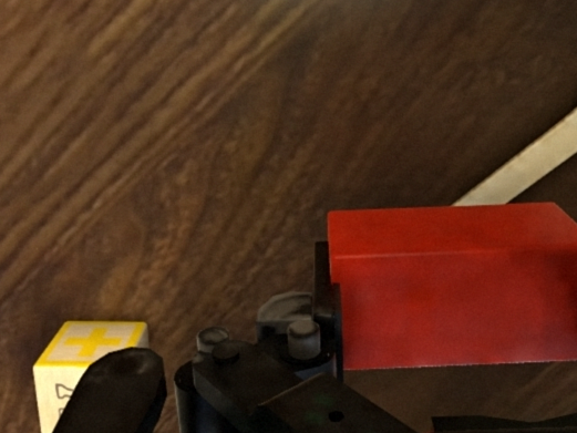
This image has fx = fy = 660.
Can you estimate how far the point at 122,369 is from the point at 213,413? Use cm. 1.8 cm
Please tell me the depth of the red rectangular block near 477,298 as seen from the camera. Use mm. 146 mm
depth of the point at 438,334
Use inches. 5.9 in
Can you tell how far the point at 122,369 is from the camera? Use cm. 11.5 cm
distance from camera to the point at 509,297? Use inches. 5.7 in
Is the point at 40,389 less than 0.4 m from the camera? Yep
